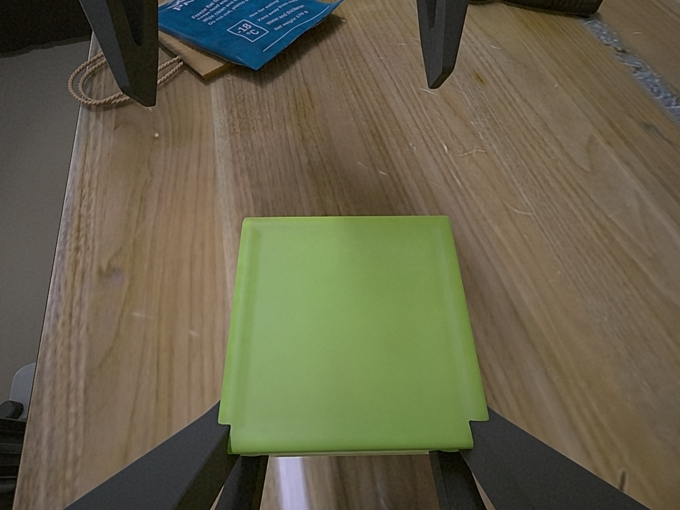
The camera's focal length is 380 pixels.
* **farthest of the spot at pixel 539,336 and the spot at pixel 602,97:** the spot at pixel 602,97
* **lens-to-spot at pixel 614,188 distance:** 26.3 cm
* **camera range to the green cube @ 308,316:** 8.5 cm
